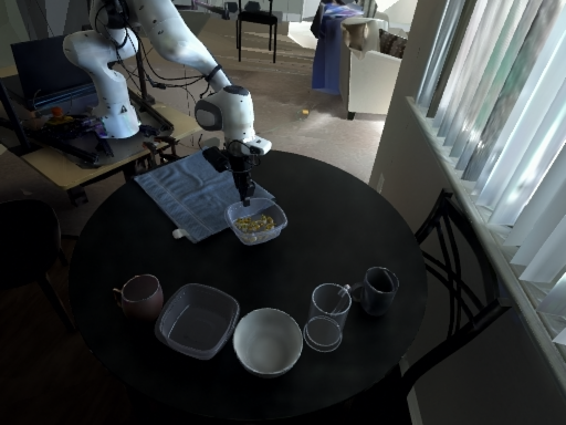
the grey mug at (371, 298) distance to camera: 0.95 m.
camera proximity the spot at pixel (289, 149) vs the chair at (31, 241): The chair at (31, 241).
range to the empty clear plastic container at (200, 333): 0.92 m.
